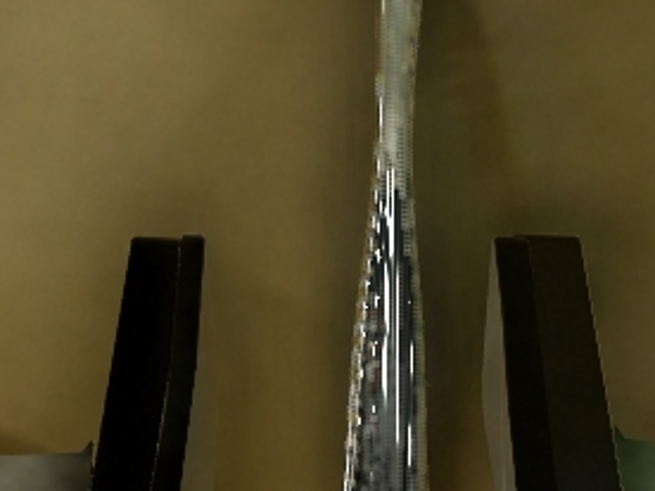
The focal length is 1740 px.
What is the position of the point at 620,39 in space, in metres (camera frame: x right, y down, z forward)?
(0.032, -0.022, 0.189)

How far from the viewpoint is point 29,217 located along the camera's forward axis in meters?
0.19

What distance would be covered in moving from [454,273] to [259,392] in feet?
0.08

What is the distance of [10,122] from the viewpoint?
192 millimetres

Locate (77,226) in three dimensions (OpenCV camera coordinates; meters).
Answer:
(-0.028, -0.002, 0.194)

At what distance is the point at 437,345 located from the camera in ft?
0.64

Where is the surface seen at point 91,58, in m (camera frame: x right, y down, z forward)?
(-0.026, -0.020, 0.190)

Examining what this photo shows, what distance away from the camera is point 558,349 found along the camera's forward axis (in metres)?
0.15

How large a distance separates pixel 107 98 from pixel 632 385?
0.07 m

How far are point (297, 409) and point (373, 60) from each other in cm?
4.0

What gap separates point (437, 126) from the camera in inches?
7.52

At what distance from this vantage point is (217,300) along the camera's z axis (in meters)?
0.20

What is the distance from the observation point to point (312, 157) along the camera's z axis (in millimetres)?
192

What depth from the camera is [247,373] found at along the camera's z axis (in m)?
0.20

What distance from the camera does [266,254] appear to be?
7.64 inches
